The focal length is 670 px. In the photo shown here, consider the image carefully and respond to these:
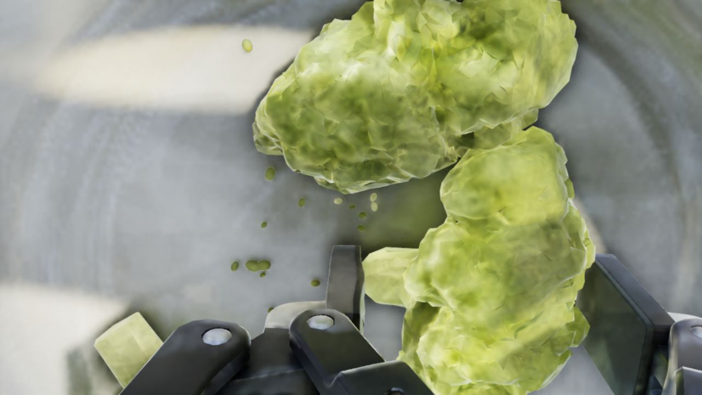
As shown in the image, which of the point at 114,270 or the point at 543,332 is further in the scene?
the point at 114,270

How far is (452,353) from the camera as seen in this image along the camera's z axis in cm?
13.8

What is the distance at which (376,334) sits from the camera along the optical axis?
0.182m

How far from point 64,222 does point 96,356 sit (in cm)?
3.9

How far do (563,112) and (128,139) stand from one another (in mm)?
106

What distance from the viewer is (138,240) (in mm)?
174

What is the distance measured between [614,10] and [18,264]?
0.151 metres

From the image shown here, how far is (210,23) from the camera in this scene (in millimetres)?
155

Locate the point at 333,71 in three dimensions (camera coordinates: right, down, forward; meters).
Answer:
(-0.003, -0.023, 0.125)

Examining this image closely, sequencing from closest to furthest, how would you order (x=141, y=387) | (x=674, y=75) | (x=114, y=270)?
(x=141, y=387)
(x=674, y=75)
(x=114, y=270)

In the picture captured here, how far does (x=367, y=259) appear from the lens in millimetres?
163

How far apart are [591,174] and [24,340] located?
0.146 metres

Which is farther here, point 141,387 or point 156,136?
point 156,136

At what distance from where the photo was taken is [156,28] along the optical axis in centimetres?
15.2

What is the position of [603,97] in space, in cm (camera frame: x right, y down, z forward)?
(6.0, -2.4, 16.0)

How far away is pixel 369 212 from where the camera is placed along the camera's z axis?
17.1 centimetres

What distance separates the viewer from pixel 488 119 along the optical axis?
127 millimetres
